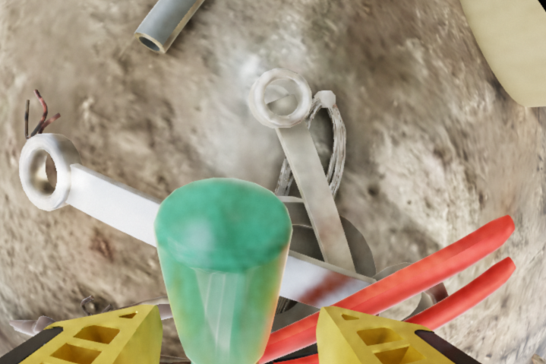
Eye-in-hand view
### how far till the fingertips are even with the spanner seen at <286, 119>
That'd be 0.055 m.

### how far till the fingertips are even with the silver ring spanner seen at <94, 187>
That'd be 0.052 m.

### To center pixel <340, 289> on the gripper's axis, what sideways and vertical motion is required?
To line the gripper up with pixel <340, 289> in its own frame, it should move 0.047 m to the right and 0.015 m down.

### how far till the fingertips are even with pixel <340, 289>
That'd be 0.029 m.

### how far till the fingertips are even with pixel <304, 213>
That'd be 0.066 m.

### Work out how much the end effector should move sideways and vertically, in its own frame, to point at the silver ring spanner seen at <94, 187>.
It's 0.073 m to the left and 0.029 m up in the gripper's frame.

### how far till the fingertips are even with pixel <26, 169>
That'd be 0.057 m.

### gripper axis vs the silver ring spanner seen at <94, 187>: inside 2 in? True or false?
false

